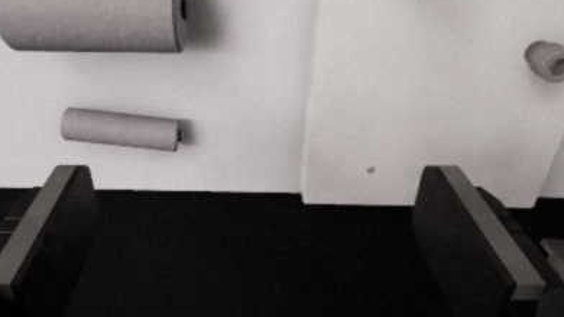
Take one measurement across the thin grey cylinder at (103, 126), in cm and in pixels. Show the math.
True size ≈ 5.1 cm
Opposite edges: (61, 122), (182, 136)
Apparent size = √((182 - 61)² + (136 - 122)²) = 122 px
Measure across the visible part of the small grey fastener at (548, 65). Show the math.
True size ≈ 1.3 cm
Opposite edges: (542, 78), (559, 44)
Apparent size = √((559 - 542)² + (78 - 44)²) = 38 px
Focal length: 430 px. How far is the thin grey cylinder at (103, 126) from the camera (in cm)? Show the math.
Depth = focal length · true size / apparent size = 430 · 5.1 / 122 = 18.0 cm
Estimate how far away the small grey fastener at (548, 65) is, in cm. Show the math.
Depth = focal length · true size / apparent size = 430 · 1.3 / 38 = 14.7 cm
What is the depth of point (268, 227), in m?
0.230
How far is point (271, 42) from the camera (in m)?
0.175
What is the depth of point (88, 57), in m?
0.179
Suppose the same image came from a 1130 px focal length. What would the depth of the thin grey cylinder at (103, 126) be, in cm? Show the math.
Depth = focal length · true size / apparent size = 1130 · 5.1 / 122 = 47.2 cm
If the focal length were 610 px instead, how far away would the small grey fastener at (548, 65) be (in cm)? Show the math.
Depth = focal length · true size / apparent size = 610 · 1.3 / 38 = 20.9 cm
